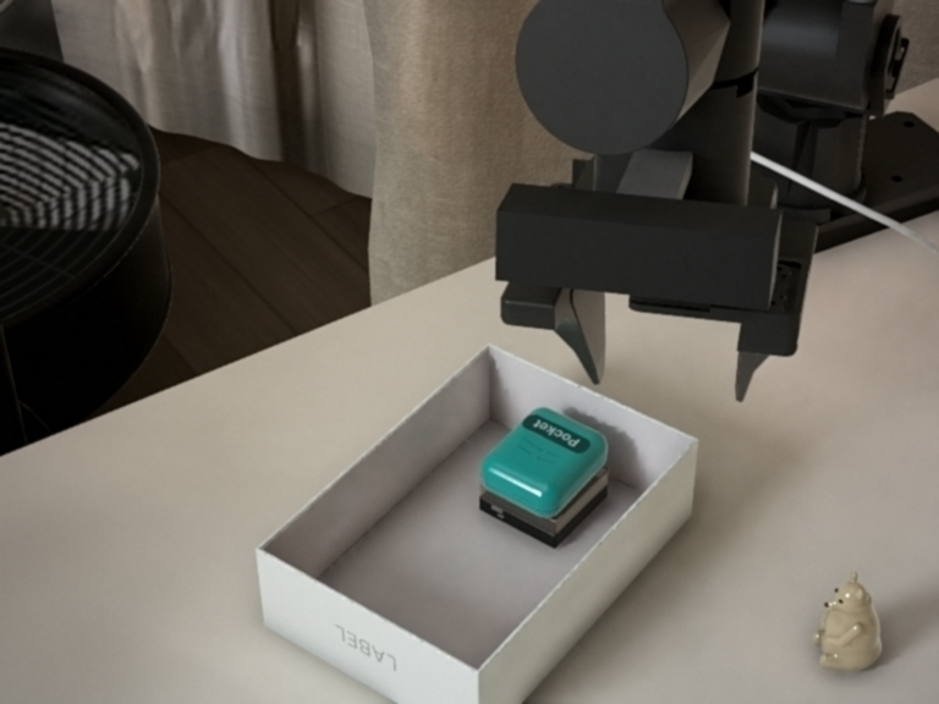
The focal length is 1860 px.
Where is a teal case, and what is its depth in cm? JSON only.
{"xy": [538, 476], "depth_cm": 80.9}
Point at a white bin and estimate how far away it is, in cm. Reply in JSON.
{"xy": [391, 523], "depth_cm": 84.2}
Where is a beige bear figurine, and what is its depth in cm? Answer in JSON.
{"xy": [840, 633], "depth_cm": 76.4}
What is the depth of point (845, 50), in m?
0.894
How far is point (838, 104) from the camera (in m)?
0.927
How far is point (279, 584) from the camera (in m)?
0.772
